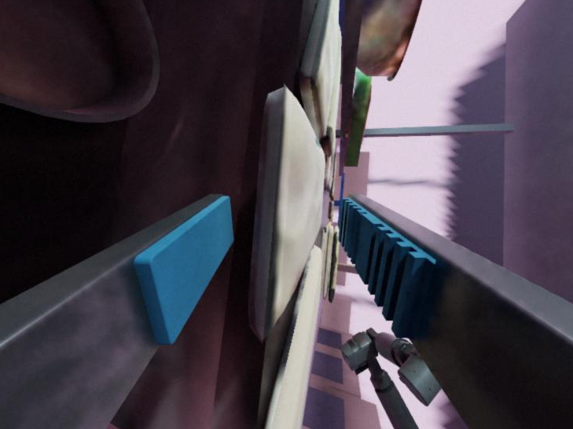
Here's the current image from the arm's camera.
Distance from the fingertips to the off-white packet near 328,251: 38.7 cm.
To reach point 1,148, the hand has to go left.
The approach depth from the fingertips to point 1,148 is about 3.0 cm.
